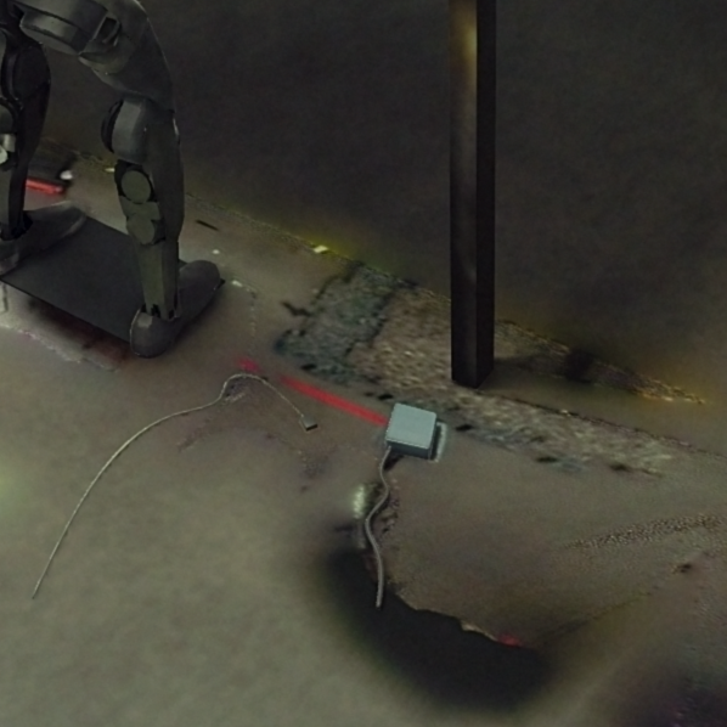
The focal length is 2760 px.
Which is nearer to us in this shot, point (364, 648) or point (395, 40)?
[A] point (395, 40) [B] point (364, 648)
B
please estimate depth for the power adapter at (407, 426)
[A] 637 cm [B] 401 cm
B
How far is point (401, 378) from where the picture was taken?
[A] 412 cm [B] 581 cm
A
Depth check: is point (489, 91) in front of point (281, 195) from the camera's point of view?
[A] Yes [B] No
A
